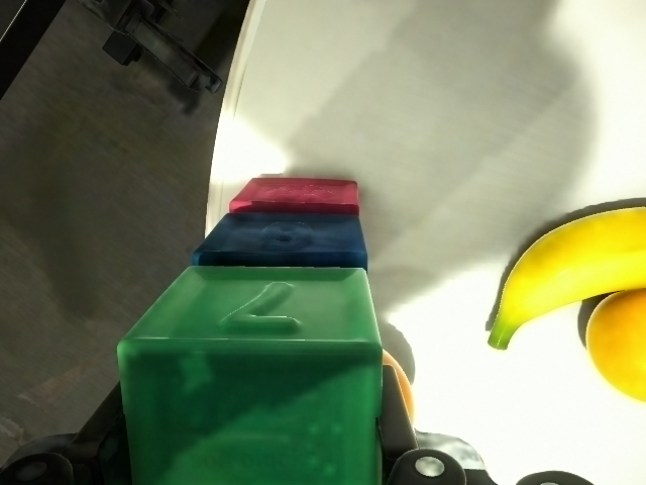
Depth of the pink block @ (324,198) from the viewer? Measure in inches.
9.2 in
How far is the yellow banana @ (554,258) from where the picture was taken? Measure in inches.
9.7 in
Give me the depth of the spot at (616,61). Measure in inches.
9.9 in
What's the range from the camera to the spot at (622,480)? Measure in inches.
12.2 in
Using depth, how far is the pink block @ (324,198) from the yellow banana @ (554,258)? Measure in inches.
4.5 in
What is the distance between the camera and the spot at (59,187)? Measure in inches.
52.7 in
